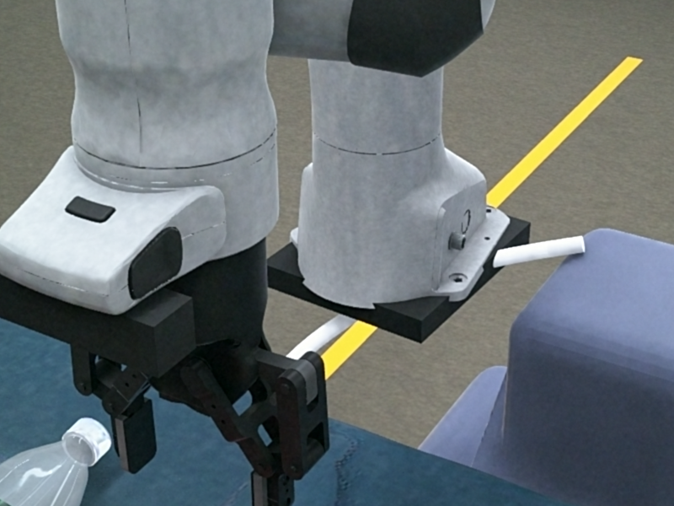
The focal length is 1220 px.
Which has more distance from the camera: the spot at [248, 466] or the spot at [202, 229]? the spot at [248, 466]
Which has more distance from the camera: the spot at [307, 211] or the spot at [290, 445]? the spot at [307, 211]
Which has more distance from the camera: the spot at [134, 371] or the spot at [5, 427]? the spot at [5, 427]
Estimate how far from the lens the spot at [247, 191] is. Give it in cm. 52.1 centimetres
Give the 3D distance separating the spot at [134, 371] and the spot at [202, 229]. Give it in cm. 12.2 centimetres
